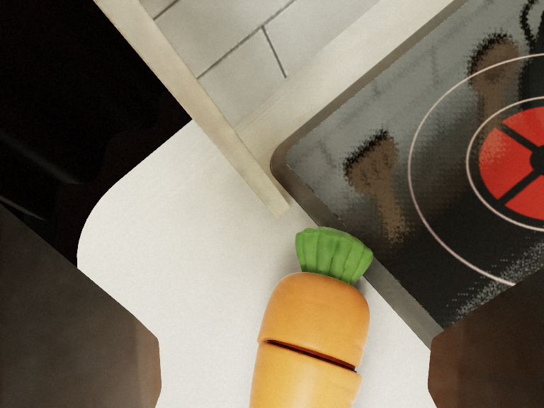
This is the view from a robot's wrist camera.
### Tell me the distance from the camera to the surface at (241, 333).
Roughly 0.198 metres from the viewpoint.

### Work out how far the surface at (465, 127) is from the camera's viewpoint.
I'd say 0.201 metres.

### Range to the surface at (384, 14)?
Its depth is about 0.251 metres.

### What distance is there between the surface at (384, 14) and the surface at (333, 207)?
I get 0.117 metres.

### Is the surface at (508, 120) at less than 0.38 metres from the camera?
Yes

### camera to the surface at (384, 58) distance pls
Roughly 0.233 metres.

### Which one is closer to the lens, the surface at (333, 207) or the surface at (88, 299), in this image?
The surface at (88, 299) is closer.

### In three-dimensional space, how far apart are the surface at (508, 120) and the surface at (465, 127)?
I'd say 0.016 metres.

